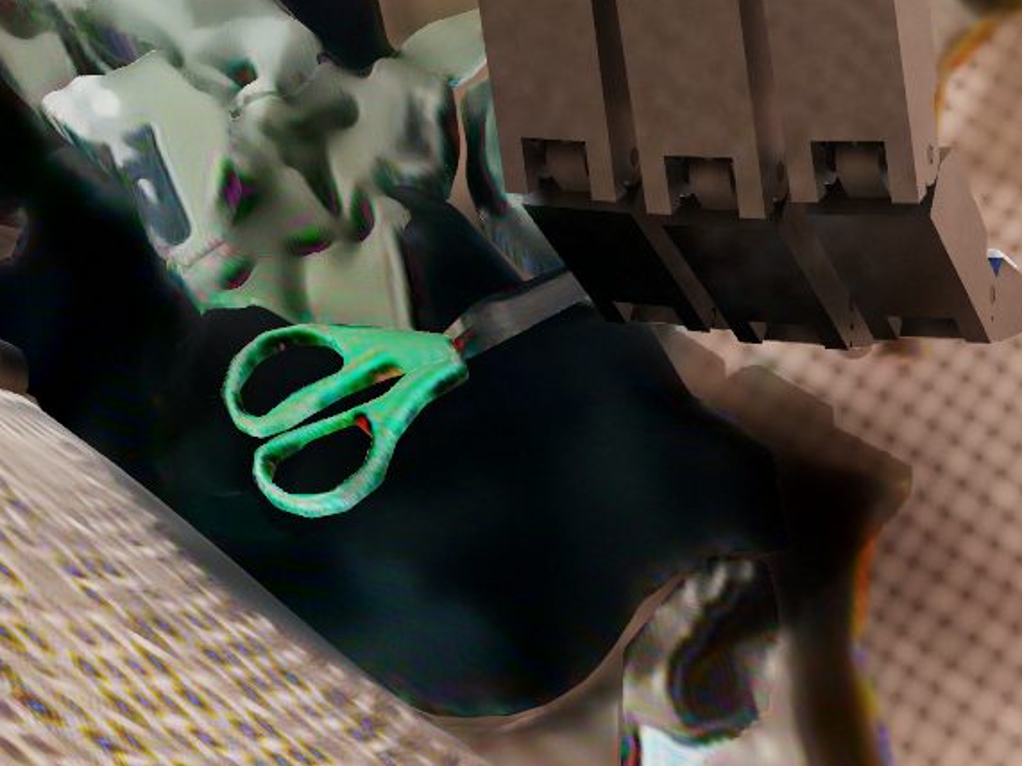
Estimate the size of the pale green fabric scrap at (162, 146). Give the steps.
Real span ≈ 6.1 cm
Edge pixels: (104, 75), (229, 228)
Span in the image = √((229 - 104)² + (228 - 75)²) = 198 px
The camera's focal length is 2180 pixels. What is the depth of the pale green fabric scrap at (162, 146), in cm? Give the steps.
Distance from the camera = focal length × real span / span in the image = 2180 × 6.1 / 198 = 67.2 cm
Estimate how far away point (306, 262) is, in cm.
63.2
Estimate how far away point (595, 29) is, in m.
0.52
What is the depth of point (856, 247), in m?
0.53
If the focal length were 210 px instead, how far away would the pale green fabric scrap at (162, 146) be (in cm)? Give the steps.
Distance from the camera = focal length × real span / span in the image = 210 × 6.1 / 198 = 6.5 cm
